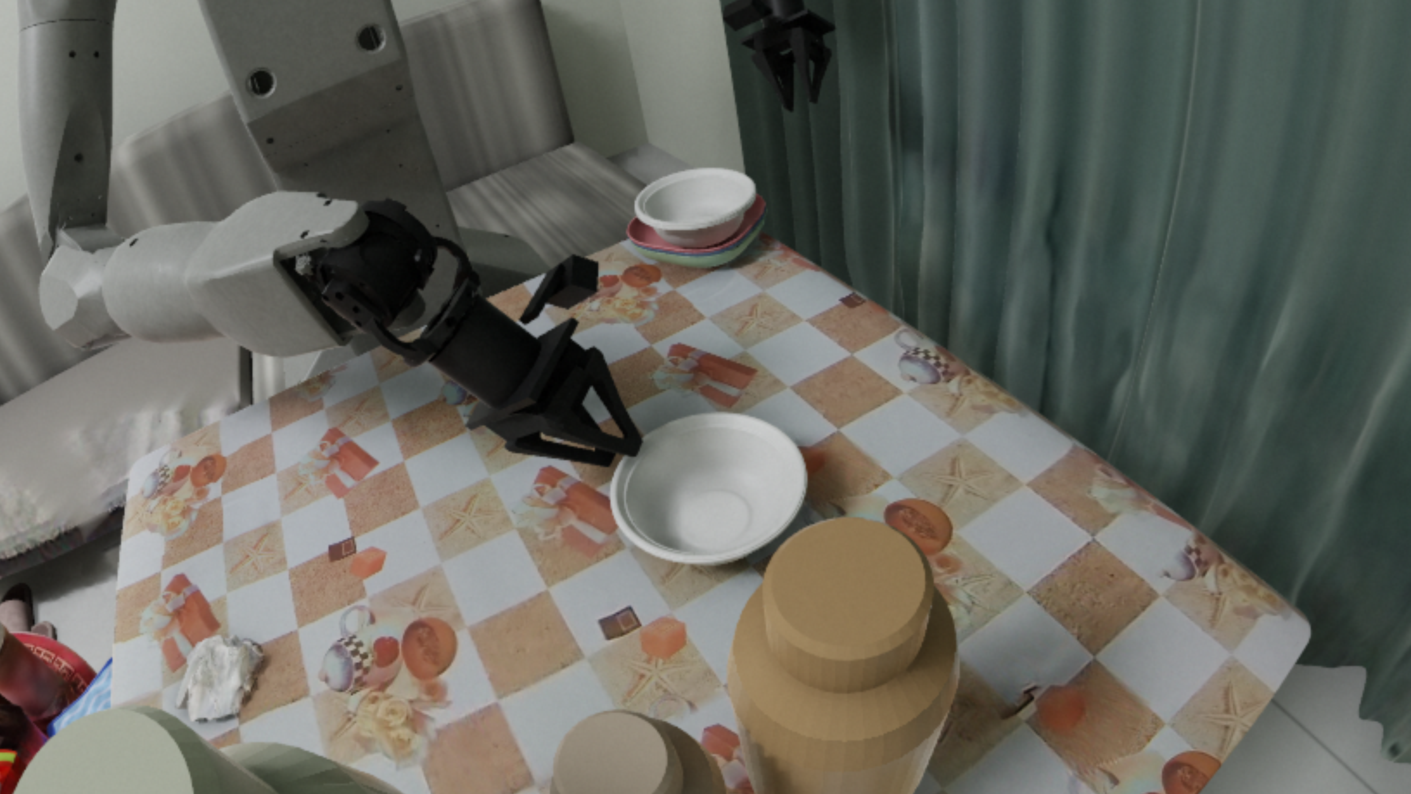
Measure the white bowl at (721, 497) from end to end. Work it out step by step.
Actual span ≈ 13.5 cm
Opposite edges: (610, 488), (805, 488)
Span in pixels = 805 - 610 = 195 px
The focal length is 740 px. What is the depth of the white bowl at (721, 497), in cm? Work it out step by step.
Distance = focal length * actual span / span in pixels = 740 * 13.5 / 195 = 51.2 cm
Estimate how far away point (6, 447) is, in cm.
141.7
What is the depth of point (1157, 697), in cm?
32.5
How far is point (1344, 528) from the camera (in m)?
0.532
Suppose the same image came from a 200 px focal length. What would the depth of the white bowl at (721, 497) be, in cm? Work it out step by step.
Distance = focal length * actual span / span in pixels = 200 * 13.5 / 195 = 13.8 cm
